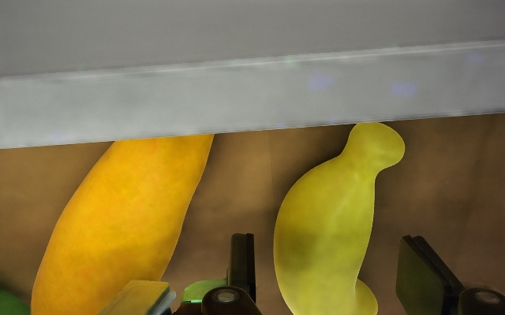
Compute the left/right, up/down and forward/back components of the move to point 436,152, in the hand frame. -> Right 1.4 inches, up 1.3 inches, forward 0.2 inches.
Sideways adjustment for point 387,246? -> Right 1.1 inches.
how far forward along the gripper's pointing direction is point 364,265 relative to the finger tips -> Roughly 1.2 inches.
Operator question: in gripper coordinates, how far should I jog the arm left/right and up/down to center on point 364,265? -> Right 0.9 inches, down 0.8 inches.
